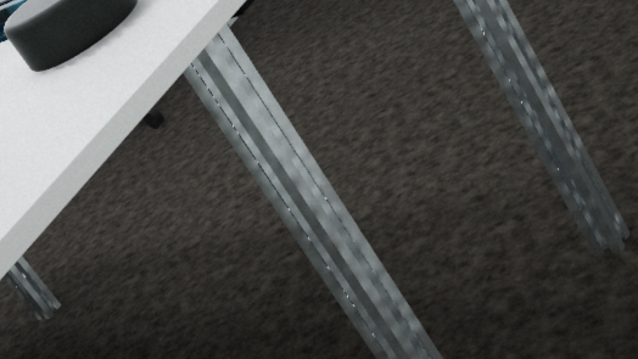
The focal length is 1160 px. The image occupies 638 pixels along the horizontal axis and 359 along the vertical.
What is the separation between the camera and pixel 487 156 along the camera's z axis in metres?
2.08

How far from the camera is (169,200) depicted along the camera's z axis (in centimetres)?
269.6

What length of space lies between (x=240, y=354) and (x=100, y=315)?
1.714ft

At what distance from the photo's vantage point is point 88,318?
7.903ft

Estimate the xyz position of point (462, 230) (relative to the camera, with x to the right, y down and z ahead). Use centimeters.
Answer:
(23.6, 8.4, 192.6)

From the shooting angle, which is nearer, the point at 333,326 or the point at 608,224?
the point at 608,224

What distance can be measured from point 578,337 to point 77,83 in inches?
33.81

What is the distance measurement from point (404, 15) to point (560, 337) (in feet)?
4.70

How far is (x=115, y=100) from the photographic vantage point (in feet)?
2.85

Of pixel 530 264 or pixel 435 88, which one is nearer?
pixel 530 264

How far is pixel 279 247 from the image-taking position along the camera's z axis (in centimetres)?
221.6

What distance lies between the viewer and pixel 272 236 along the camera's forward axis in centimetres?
226.9

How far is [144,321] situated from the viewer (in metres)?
2.26

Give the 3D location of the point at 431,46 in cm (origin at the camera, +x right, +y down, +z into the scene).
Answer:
(25.4, -30.0, 261.6)

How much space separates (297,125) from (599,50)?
751mm

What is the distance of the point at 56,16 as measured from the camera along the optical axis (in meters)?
1.03

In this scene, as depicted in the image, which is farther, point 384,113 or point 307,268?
point 384,113
